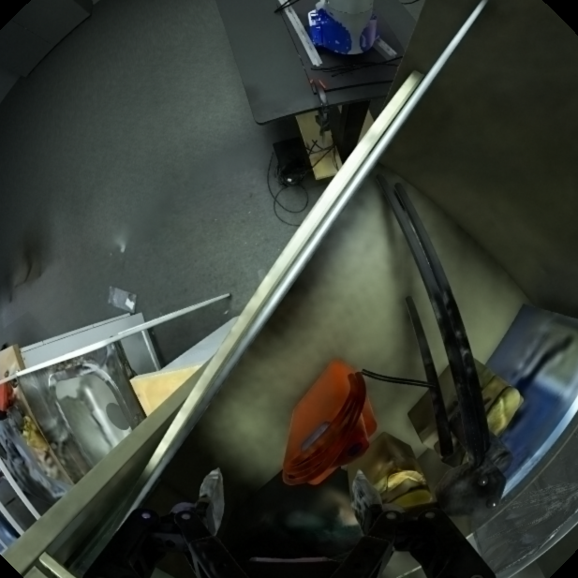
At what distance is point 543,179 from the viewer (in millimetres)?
112

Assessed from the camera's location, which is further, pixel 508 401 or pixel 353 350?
pixel 353 350

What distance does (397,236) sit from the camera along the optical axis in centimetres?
29.3

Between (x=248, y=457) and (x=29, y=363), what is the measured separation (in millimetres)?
984

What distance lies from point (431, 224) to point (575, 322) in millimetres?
218

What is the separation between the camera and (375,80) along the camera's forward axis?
1.708 feet

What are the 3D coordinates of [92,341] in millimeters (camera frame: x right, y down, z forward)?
(-951, 251, 1033)

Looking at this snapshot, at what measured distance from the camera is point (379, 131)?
0.13 metres

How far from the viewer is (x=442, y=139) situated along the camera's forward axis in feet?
0.55

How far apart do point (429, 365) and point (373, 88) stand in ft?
2.24

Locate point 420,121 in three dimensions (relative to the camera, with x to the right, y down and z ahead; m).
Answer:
(0.104, -0.133, 0.166)

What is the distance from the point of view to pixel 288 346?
322mm

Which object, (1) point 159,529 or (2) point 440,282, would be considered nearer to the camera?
(1) point 159,529

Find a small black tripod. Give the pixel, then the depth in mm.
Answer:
(470, 424), 119 mm

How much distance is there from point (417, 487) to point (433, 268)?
24.4cm

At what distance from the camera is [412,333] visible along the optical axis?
30.4 centimetres

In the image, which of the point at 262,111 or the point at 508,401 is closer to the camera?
the point at 508,401

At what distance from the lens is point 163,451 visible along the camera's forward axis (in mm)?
166
